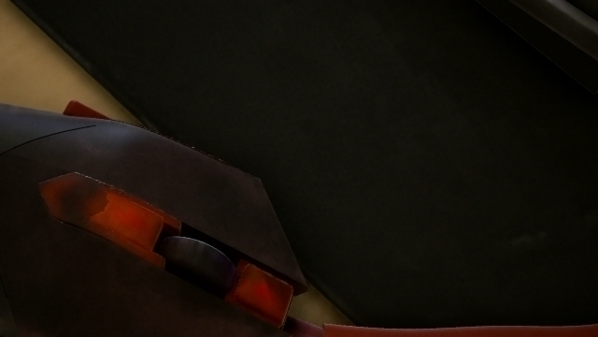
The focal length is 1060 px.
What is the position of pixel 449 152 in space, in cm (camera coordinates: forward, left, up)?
(29.2, -4.2, 0.5)

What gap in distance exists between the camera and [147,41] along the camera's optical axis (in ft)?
1.002

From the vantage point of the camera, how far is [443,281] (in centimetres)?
26.7

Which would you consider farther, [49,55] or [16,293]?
[49,55]

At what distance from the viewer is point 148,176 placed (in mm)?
244

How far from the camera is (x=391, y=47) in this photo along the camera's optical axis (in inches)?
12.29

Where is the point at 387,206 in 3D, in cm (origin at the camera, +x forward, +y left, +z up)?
(27.9, -2.3, -1.0)

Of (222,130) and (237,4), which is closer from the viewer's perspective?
(222,130)

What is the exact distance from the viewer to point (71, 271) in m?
0.226

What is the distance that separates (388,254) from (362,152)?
33 mm

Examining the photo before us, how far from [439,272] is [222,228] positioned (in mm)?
59

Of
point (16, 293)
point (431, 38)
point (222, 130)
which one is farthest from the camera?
point (431, 38)

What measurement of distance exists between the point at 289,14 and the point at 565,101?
0.085 m

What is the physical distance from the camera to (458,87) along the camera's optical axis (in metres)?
0.305

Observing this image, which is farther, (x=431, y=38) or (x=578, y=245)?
(x=431, y=38)

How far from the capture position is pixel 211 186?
254mm

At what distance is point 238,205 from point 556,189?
0.298ft

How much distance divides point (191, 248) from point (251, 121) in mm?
65

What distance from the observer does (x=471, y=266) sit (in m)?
0.271

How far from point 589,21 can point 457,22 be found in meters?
0.045

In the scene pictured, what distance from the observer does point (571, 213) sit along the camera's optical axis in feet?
0.928

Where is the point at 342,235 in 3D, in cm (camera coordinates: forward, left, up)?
(27.3, -1.1, -1.7)

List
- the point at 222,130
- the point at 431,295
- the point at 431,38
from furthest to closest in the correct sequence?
1. the point at 431,38
2. the point at 222,130
3. the point at 431,295
